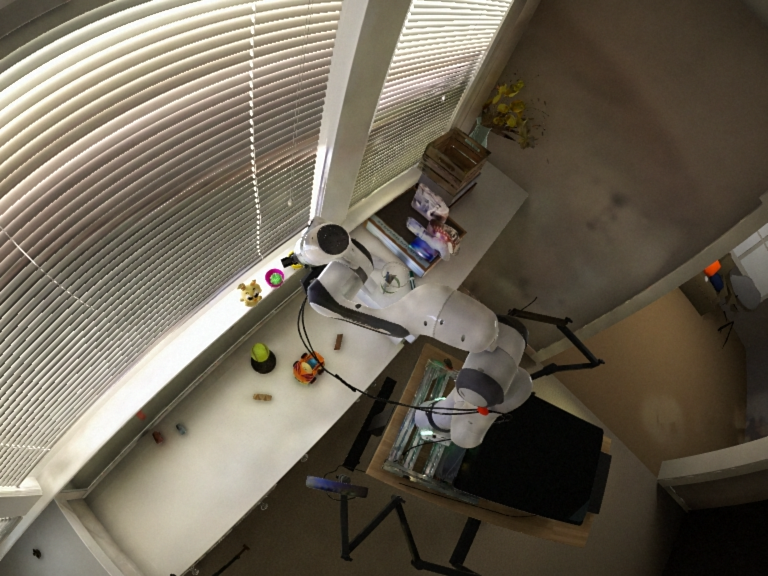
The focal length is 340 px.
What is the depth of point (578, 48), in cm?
99.9
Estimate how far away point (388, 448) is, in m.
1.181
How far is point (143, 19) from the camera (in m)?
0.220
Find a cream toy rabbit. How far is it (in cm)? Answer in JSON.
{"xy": [249, 300], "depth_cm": 86.7}
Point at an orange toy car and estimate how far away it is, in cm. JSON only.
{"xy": [310, 367], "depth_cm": 111.3}
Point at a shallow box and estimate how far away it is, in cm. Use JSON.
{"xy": [384, 220], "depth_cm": 123.6}
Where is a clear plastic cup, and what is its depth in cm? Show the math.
Location: (389, 289)
Endpoints: (395, 262), (395, 293)
Apparent size = 293 - 262 = 31 px
True size ≈ 10.2 cm
Distance from the camera = focal length × true size / apparent size = 340 × 10.2 / 31 = 111.9 cm
